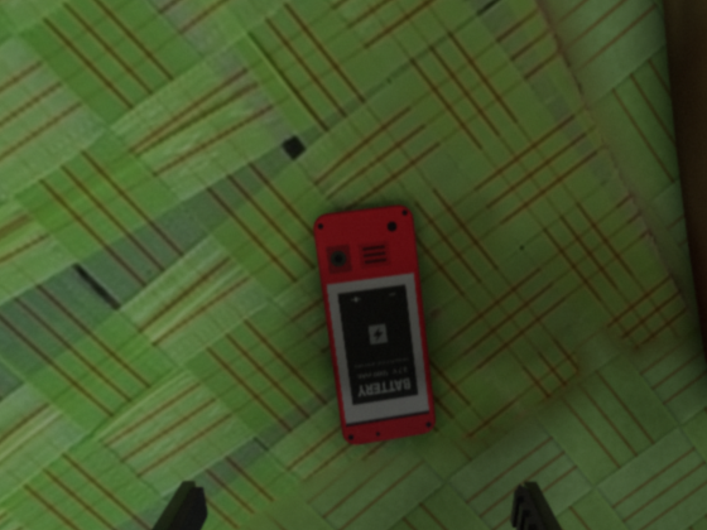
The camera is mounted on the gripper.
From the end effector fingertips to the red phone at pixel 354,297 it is eight centimetres.
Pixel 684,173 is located twenty-one centimetres from the end effector's fingertips.
